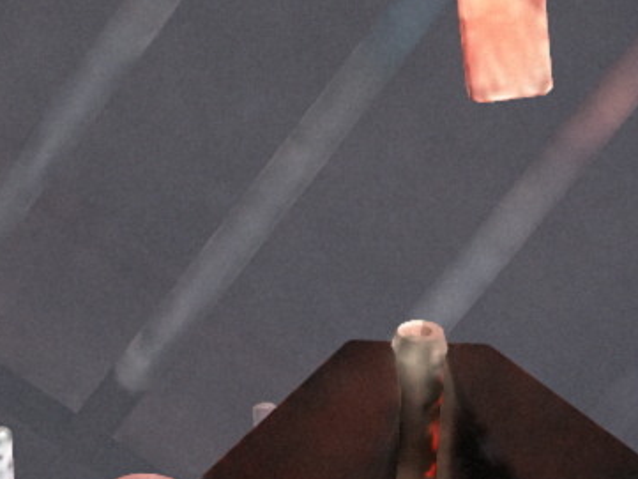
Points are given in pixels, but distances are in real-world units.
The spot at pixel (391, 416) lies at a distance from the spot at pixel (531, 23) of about 0.06 m.
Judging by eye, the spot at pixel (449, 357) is 0.10 m from the camera.
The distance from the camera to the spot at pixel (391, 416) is 0.09 m.
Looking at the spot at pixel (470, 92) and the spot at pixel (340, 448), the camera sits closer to the spot at pixel (340, 448).
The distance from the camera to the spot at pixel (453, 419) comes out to 0.10 m.
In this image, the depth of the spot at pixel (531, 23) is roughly 0.13 m.
